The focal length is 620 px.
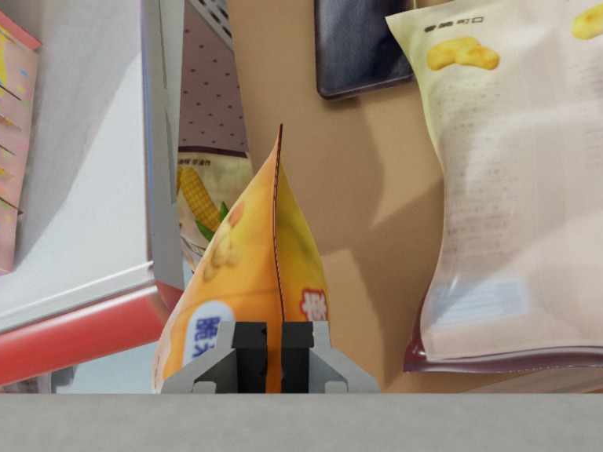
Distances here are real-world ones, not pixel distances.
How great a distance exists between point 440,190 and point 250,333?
0.263 m

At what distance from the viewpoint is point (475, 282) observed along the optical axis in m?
0.318

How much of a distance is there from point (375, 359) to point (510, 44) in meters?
0.205

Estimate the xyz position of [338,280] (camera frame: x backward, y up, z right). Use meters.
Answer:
(-0.422, -0.037, 0.026)

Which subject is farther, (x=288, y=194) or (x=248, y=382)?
(x=288, y=194)

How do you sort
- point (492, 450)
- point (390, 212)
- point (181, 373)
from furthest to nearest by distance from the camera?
point (390, 212), point (181, 373), point (492, 450)

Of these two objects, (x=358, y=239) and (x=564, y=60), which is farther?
(x=358, y=239)

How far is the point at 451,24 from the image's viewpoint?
14.75 inches

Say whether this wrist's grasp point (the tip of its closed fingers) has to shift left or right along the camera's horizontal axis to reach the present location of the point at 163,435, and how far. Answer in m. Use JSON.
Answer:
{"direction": "left", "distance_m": 0.021}

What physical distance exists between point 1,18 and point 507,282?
36.1 centimetres

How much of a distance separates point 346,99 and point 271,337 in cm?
29.6

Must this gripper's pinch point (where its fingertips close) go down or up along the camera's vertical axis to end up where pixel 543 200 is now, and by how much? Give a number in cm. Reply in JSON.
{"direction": "up", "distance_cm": 4.9}

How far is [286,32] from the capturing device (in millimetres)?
500

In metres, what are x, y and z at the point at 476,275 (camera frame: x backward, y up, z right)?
(-0.317, -0.025, 0.090)

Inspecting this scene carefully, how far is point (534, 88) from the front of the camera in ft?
1.090

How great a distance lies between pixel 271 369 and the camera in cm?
19.5

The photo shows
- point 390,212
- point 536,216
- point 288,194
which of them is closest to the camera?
point 288,194

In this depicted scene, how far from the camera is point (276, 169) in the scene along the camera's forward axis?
0.223 m

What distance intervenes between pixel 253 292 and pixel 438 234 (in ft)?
0.723

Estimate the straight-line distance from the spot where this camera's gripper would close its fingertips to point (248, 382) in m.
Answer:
0.021

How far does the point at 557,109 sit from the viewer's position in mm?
322

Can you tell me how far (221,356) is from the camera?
0.560 ft

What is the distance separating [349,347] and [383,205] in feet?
0.330

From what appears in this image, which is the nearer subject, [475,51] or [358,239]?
[475,51]

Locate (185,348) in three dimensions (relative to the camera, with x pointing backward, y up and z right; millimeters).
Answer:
(-218, -44, -41)

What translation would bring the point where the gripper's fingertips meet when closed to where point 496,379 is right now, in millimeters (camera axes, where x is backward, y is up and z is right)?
(-165, -54, 122)

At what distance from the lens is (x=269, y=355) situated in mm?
199
